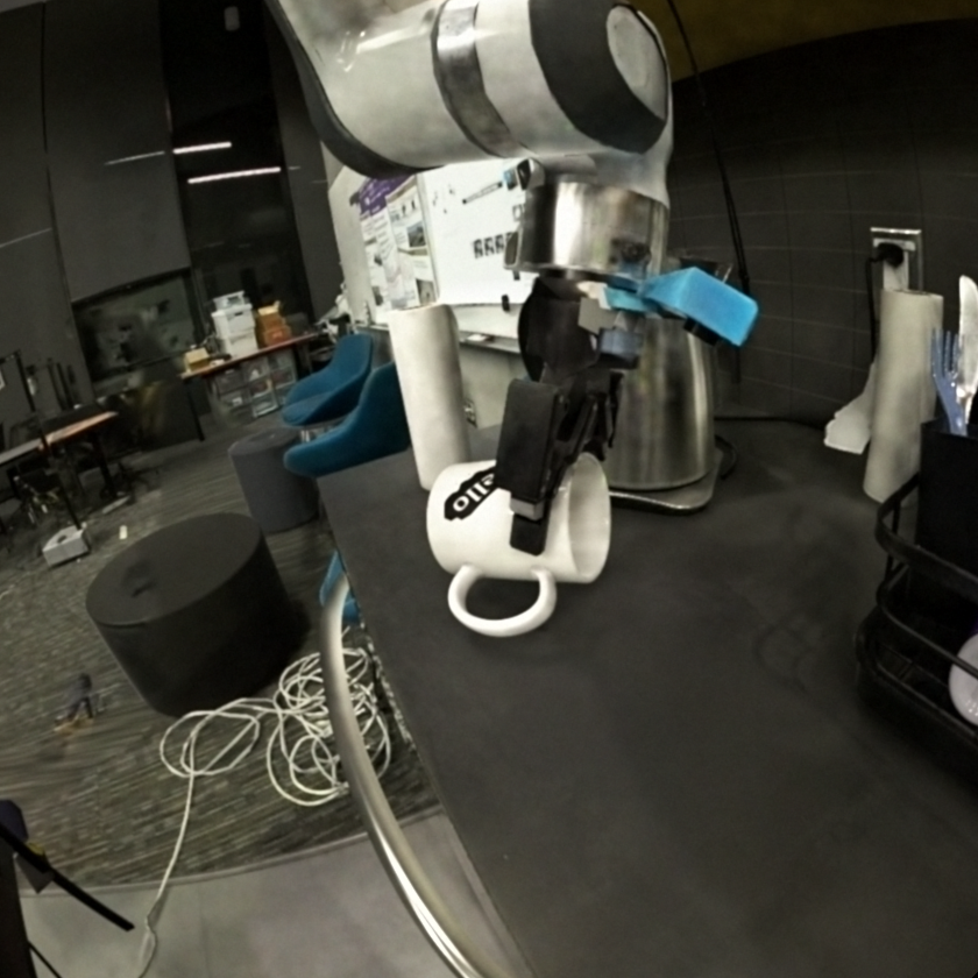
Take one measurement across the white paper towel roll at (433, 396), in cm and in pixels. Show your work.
True span ≈ 6.6 cm
Opposite edges: (404, 402), (463, 390)
Span in the image = √((463 − 404)² + (402 − 390)²) = 60 px
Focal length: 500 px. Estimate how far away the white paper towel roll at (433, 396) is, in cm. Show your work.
Depth = focal length × true span ÷ span in the image = 500 × 6.6 ÷ 60 = 55.0 cm
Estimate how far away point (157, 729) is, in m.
1.30
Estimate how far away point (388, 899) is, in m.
0.79
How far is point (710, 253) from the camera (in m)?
0.61
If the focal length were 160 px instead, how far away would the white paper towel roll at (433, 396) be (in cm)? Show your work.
Depth = focal length × true span ÷ span in the image = 160 × 6.6 ÷ 60 = 17.6 cm
